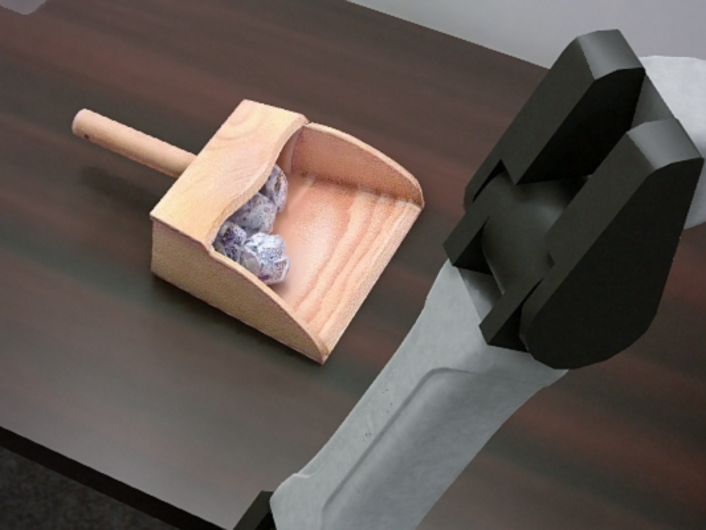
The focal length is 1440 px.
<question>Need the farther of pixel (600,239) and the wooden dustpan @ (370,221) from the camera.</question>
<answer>wooden dustpan @ (370,221)</answer>
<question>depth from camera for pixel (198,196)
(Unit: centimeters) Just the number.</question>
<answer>111.7</answer>
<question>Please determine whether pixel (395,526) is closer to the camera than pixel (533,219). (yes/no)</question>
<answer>No</answer>
